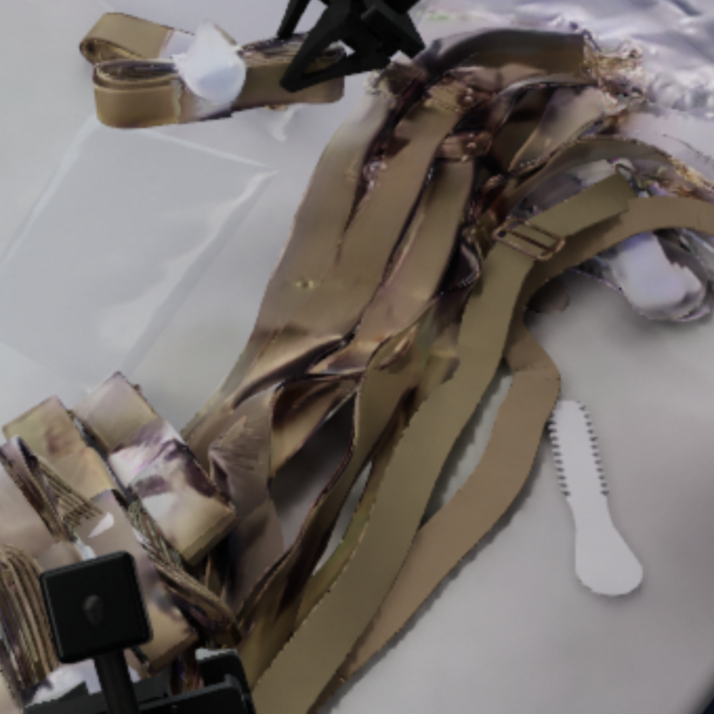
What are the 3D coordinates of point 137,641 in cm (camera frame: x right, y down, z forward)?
(-9.6, 12.4, 66.4)

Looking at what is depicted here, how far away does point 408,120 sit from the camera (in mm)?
1296

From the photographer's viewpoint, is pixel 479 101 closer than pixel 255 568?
No

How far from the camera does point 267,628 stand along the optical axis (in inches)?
39.58

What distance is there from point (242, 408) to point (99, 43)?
421mm

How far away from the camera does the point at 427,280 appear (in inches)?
48.32

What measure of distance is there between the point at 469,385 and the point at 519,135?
26.0 centimetres

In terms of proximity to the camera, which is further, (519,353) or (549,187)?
(549,187)

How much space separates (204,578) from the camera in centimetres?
100.5

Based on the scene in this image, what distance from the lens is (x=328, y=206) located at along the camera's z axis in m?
1.274

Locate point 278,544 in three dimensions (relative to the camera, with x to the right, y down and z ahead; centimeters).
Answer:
(-5.4, 12.9, 104.8)

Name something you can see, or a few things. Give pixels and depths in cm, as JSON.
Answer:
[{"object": "wrapped beige strap", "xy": [179, 509], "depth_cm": 99.3}, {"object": "flat clear plastic bag", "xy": [141, 227], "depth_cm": 126.6}]

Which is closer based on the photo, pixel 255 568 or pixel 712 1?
pixel 255 568

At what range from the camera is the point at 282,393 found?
1130 millimetres

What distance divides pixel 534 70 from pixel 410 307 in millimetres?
293

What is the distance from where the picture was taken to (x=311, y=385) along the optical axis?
3.729 ft

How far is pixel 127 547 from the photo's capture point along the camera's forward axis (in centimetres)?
97.9
